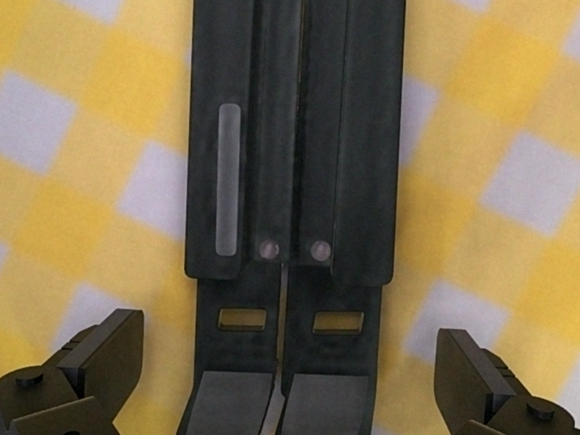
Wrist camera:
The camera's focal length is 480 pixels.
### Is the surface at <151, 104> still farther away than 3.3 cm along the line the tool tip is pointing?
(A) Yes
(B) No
B

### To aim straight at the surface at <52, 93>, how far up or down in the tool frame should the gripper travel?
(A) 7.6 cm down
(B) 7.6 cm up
B

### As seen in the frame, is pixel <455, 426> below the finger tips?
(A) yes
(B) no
A

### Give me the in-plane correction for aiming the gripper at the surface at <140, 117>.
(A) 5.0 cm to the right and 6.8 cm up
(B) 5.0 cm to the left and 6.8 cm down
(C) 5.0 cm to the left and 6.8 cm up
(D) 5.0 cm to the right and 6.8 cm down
C

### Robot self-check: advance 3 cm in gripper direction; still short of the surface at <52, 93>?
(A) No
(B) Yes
A

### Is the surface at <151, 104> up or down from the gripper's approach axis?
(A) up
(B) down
A

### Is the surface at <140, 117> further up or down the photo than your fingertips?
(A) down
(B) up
B

